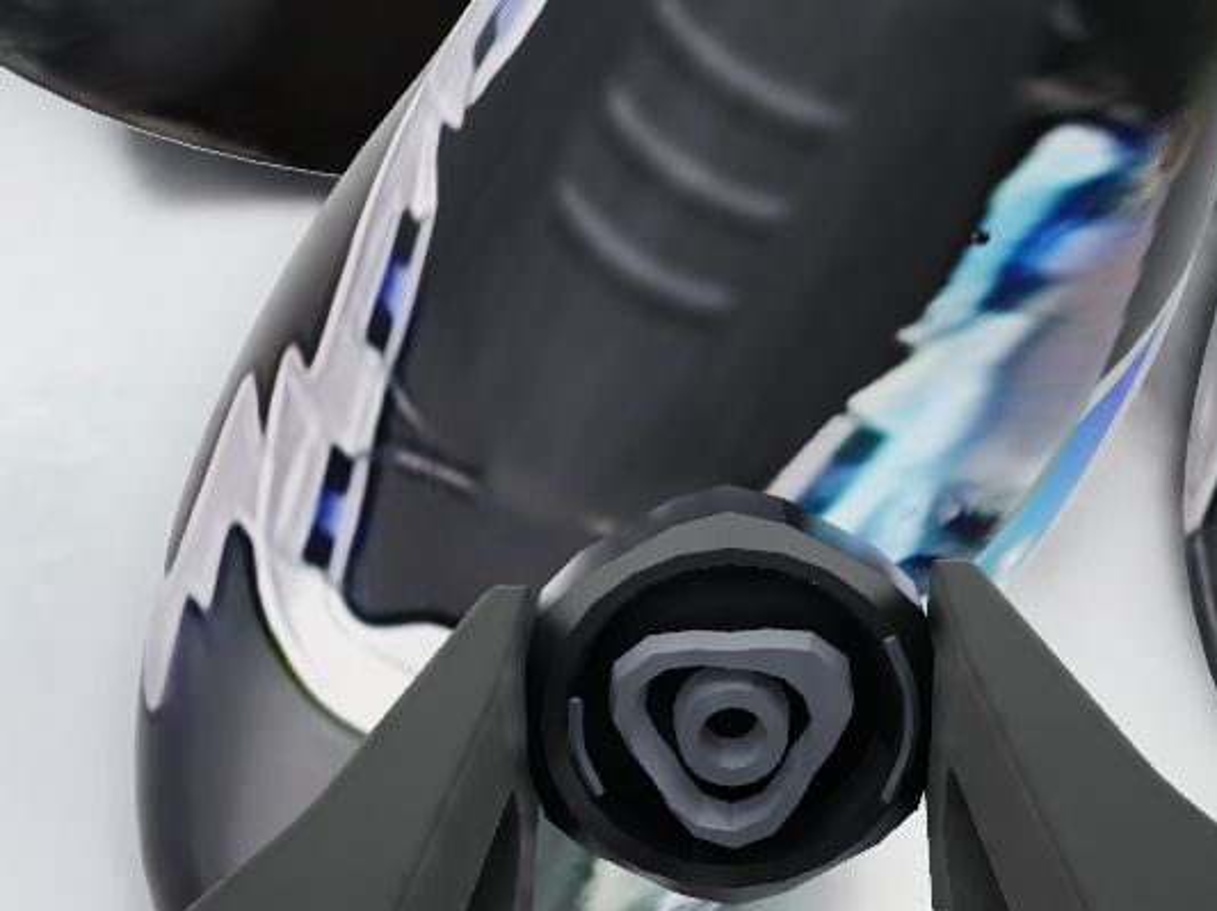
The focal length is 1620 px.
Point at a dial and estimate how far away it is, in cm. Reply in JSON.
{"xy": [692, 633], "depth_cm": 11.3}
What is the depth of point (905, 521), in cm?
24.4
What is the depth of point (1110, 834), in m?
0.078
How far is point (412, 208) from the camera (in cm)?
23.3
